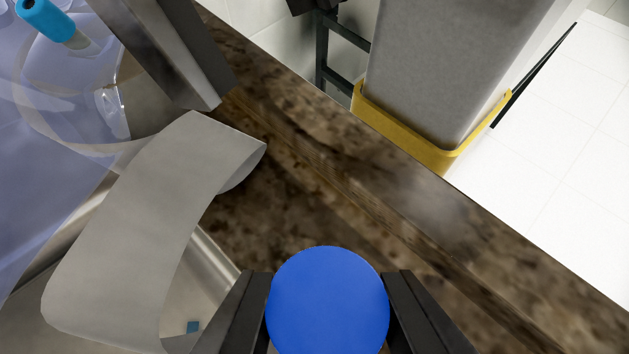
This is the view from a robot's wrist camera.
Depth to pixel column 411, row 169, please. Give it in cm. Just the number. 19.2
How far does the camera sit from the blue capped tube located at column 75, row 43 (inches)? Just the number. 7.2
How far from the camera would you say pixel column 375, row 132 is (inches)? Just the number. 8.1
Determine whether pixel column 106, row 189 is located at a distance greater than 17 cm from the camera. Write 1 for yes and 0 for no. 1
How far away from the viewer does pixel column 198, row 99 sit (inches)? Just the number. 3.2
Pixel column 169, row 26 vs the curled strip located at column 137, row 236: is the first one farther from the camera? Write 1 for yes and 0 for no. 0
